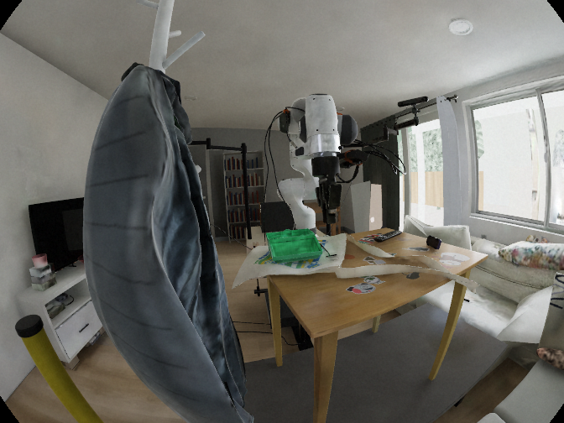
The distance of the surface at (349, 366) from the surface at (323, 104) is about 95.9 cm.
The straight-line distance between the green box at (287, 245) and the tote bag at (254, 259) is 10.4 cm.
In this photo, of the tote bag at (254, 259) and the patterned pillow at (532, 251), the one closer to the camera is the tote bag.
